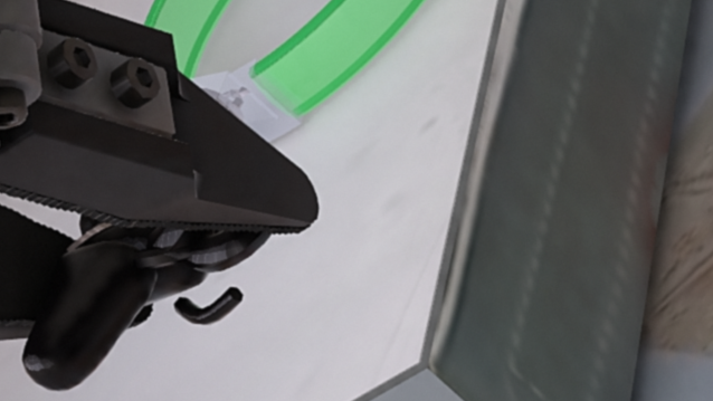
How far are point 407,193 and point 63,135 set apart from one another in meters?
0.20

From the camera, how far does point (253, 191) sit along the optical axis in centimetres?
49.7

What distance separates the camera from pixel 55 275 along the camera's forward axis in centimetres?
51.4

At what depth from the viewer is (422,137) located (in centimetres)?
66.3

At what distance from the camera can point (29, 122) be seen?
0.46 meters

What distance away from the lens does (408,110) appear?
26.56 inches

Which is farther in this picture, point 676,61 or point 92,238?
point 676,61

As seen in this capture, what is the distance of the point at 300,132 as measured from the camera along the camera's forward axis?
0.70m

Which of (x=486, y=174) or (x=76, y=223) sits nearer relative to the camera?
(x=486, y=174)

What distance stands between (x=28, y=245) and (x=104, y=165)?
0.05m

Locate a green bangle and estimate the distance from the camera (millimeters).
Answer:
[276,95], 697 millimeters

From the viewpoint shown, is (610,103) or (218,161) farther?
(610,103)

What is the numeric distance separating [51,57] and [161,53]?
2.0 cm

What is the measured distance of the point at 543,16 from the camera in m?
0.59

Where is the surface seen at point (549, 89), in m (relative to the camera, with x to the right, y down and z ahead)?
(0.028, -0.016, 0.584)

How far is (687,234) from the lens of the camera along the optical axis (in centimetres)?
58.6

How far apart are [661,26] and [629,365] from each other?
0.238 feet

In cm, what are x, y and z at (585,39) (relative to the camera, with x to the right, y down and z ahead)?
(3.4, -2.4, 59.9)
